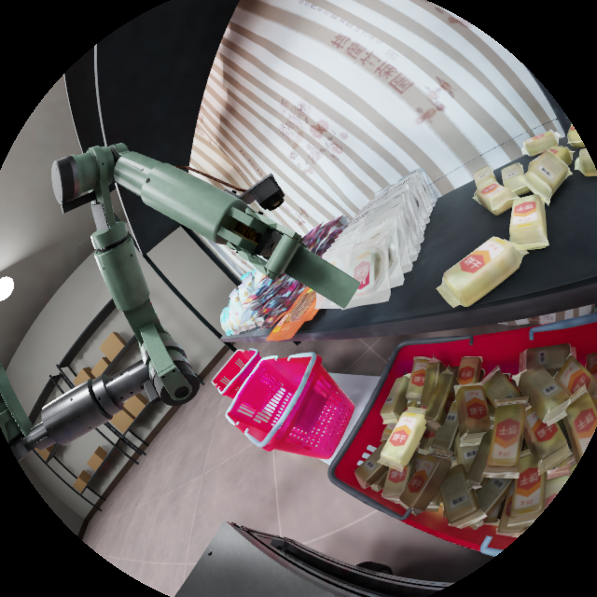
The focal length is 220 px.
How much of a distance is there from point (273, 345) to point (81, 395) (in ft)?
5.714

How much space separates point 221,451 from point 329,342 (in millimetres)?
924

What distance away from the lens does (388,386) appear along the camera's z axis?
12.29 inches

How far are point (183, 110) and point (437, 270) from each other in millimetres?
830

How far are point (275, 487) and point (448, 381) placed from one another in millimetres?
744

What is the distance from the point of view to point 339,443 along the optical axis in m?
0.495

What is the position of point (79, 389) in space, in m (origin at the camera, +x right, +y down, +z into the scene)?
(-0.330, 0.137, 0.201)

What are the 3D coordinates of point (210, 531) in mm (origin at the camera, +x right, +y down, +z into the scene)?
(-374, 988, 523)

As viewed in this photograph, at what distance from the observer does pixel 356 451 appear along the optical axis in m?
0.260

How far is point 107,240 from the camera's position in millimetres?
204

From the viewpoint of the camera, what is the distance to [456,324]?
167mm

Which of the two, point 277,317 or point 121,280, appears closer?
point 121,280

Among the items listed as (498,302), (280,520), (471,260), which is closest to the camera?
(498,302)

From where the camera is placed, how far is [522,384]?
0.143 metres

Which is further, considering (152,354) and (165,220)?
(165,220)

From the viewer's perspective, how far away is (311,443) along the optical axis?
0.569 metres

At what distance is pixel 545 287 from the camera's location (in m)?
0.089
